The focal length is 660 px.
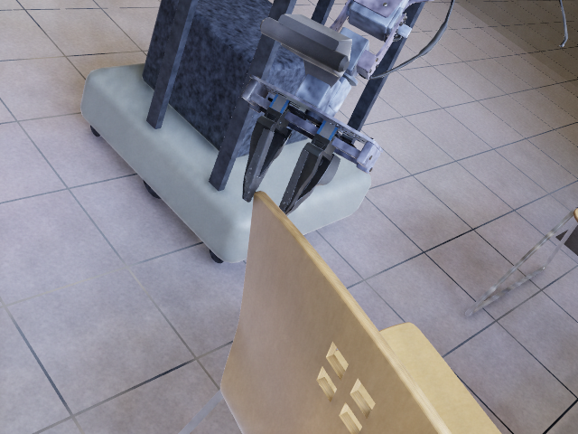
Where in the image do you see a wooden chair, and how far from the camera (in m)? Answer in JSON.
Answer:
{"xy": [480, 305], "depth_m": 1.955}

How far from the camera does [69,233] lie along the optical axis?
162.1 cm

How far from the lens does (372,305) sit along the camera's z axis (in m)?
1.814

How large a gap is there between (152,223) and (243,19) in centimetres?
58.6

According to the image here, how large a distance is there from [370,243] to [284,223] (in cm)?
144.2

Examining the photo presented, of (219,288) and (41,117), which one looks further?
(41,117)

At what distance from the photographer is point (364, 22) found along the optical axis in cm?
64.1

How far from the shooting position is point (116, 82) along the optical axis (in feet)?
5.922

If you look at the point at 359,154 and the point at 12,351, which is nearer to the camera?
the point at 359,154

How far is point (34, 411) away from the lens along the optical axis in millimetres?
1257

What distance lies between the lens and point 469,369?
1760mm

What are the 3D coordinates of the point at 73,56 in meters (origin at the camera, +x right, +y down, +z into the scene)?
(-0.722, -0.537, 2.213)

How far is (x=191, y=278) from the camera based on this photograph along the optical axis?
1653 mm

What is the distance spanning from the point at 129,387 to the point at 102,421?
0.096 meters

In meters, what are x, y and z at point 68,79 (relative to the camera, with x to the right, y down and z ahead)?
(-0.704, -0.439, 2.105)

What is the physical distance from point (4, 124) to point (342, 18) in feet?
4.794

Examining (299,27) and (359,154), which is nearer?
(299,27)

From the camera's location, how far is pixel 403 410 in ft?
1.630
